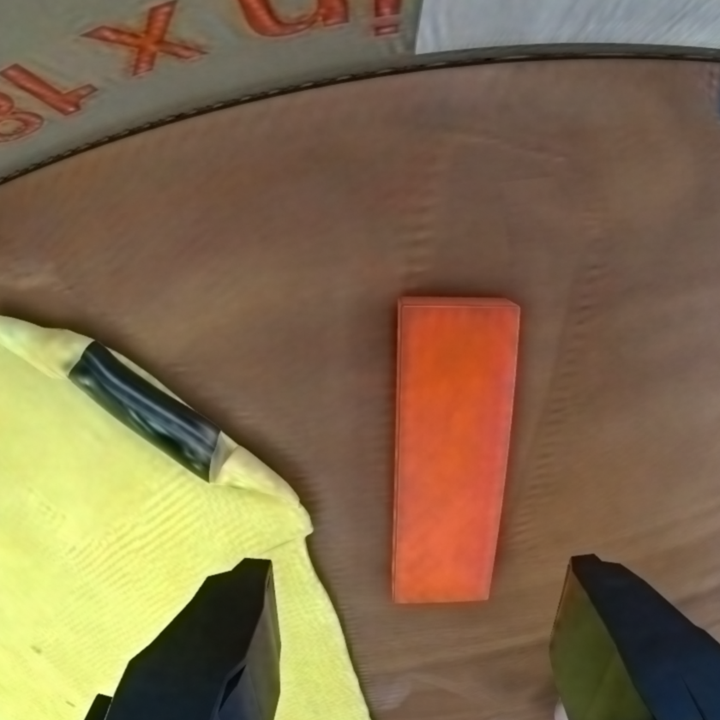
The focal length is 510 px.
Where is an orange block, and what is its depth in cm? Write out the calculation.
Position in the image: (447, 535)
Endpoints: (395, 449), (508, 451)
Size in pixels = √((508 − 395)² + (451 − 449)²) = 113 px
Physical size ≈ 2.9 cm
Distance = focal length × physical size / size in pixels = 510 × 2.9 / 113 = 13.1 cm
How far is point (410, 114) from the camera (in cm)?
11.8
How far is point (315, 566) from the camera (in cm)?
14.5
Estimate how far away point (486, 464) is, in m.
0.123
